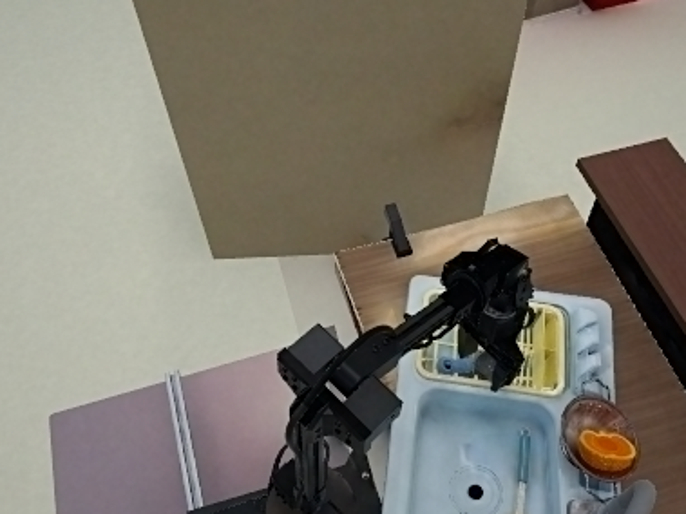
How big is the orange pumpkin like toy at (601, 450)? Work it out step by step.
Physical span ≈ 6.2 cm
Opposite edges: (579, 450), (634, 450)
Span in the image = 634 − 579 = 55 px
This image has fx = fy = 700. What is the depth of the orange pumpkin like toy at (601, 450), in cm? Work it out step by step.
Distance = focal length × physical span ÷ span in the image = 700 × 6.2 ÷ 55 = 78.9 cm
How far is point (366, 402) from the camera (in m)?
0.566
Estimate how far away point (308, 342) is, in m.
0.597
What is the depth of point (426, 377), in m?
0.874
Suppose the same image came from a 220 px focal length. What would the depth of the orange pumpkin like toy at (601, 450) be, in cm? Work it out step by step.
Distance = focal length × physical span ÷ span in the image = 220 × 6.2 ÷ 55 = 24.8 cm
